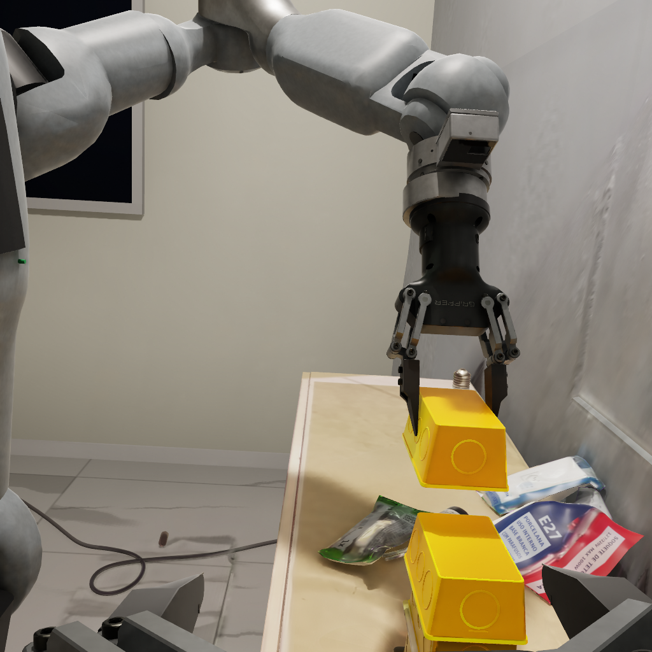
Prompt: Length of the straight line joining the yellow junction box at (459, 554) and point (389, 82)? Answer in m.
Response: about 0.432 metres

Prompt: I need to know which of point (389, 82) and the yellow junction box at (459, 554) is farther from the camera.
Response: point (389, 82)

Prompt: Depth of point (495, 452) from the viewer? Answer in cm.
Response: about 50.9 centimetres

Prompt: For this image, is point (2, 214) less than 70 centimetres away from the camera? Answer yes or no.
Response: yes

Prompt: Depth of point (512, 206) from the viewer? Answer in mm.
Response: about 1336 millimetres

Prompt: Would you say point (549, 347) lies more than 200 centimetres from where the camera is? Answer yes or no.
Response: no

